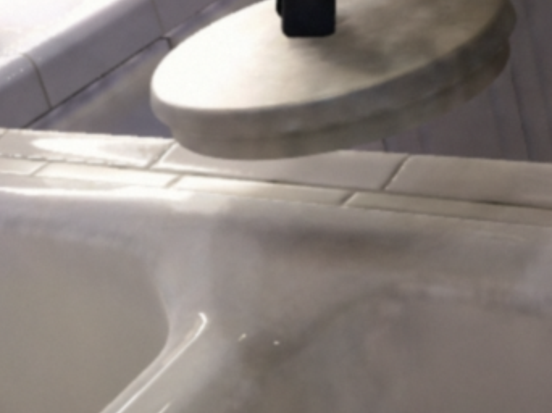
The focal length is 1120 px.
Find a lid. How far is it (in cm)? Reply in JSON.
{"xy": [418, 55], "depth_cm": 41.9}
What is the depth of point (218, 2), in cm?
115.0
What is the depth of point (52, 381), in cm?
68.8
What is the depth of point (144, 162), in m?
0.654
